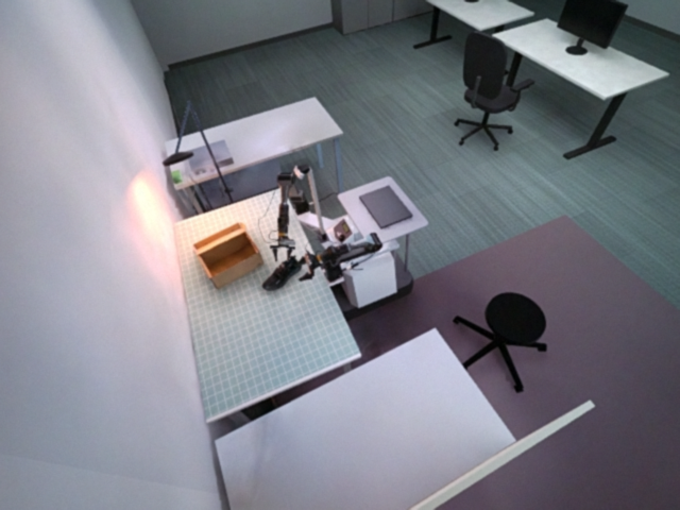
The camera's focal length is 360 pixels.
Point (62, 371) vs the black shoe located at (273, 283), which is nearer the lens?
Point (62, 371)
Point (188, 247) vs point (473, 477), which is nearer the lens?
Point (473, 477)
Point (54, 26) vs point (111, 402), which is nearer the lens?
Point (111, 402)
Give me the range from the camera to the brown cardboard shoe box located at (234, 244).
225cm
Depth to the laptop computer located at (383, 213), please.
230cm
